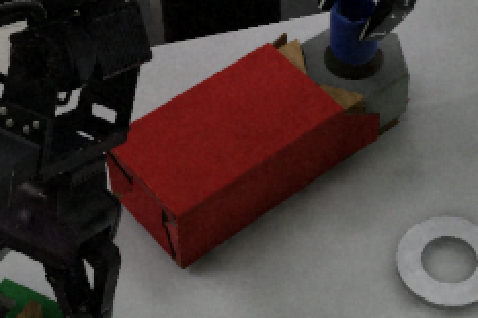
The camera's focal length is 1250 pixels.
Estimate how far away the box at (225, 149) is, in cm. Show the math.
True span ~ 17.8 cm
Endpoints: (131, 213), (319, 87)
Apparent span = sqrt((319 - 131)**2 + (213 - 87)**2) = 226 px
Distance from the camera = focal length * true span / apparent span = 1250 * 17.8 / 226 = 98.5 cm
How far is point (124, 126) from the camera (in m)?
0.85
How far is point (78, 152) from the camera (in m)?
0.80
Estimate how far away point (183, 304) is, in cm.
93.5
